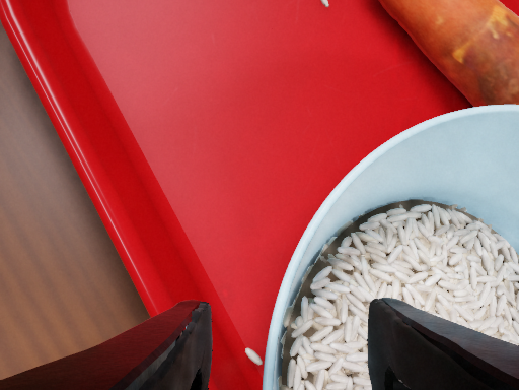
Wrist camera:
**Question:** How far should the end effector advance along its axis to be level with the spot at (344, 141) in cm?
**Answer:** 7.4 cm.

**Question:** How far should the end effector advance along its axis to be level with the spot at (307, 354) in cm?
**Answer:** 2.5 cm.

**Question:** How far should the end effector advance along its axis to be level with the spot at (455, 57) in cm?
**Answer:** 7.8 cm.

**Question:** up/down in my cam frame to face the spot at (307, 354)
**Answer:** Down.

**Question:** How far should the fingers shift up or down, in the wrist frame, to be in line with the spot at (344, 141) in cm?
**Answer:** Up: 1.8 cm.

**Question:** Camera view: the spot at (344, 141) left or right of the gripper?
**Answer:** Right.

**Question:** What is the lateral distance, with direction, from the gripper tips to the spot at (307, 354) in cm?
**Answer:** Right: 0.6 cm.

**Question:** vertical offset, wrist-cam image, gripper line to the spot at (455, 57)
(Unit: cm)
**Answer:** Up: 4.3 cm.

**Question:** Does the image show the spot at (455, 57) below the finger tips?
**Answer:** No.

